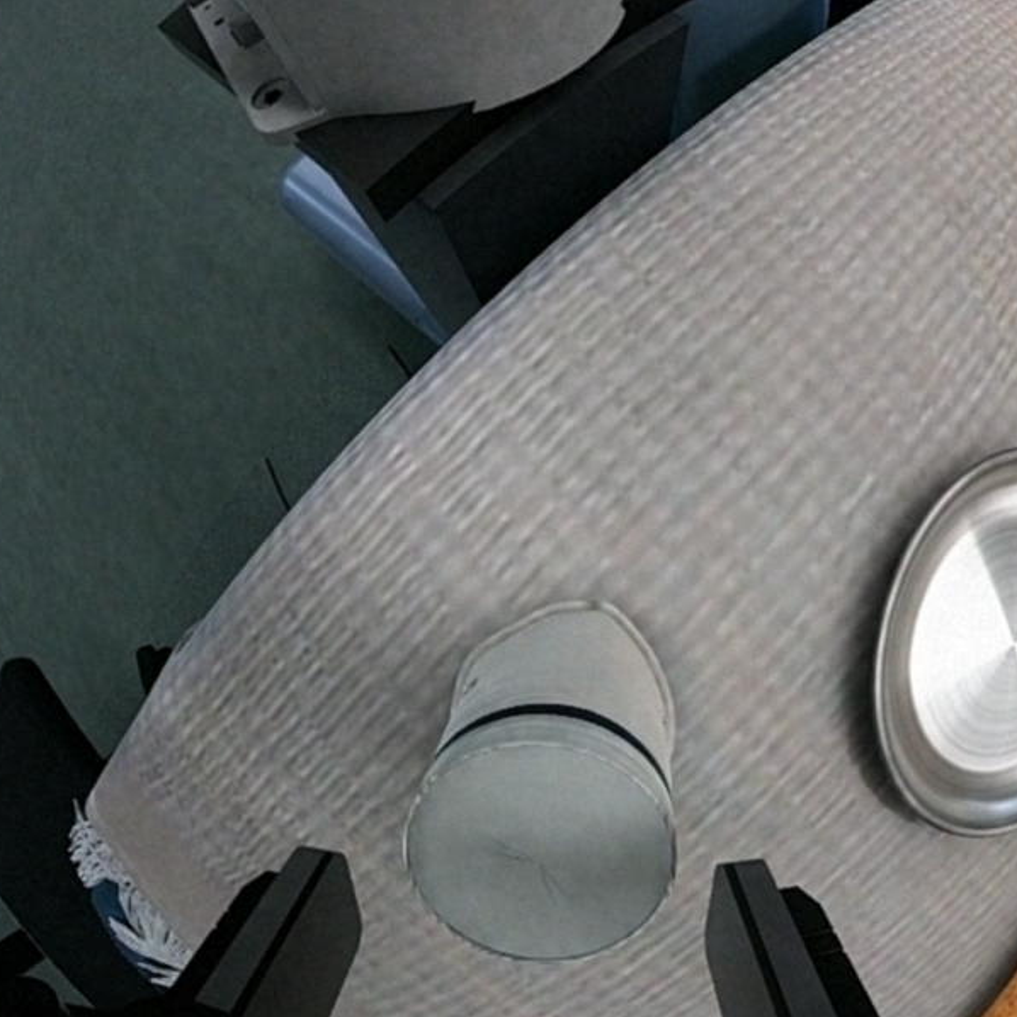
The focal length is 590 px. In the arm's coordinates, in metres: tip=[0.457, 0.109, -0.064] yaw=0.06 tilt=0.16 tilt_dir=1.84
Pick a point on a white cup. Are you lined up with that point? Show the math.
White cup: pixel (565, 823)
Going straight down, the gripper lands at: (537, 861)
Offset right in the picture: about 0.005 m
Offset up in the picture: about 0.009 m
Picture right, in the arm's axes = (cos(yaw), sin(yaw)) = (cos(0.06), sin(0.06)) = (0.998, 0.060)
Picture up, in the arm's axes = (-sin(yaw), cos(yaw)) = (-0.060, 0.998)
Move = offset right * picture right + offset up * picture up = 0.005 * (0.998, 0.060) + 0.009 * (-0.060, 0.998) = (0.004, 0.009) m
New position = tip + move = (0.457, 0.109) + (0.004, 0.009) = (0.461, 0.118) m
Distance to move = sqrt(0.004^2 + 0.009^2) = 0.010 m
Lined up (within 0.02 m)? 0.010 < 0.02, so yes
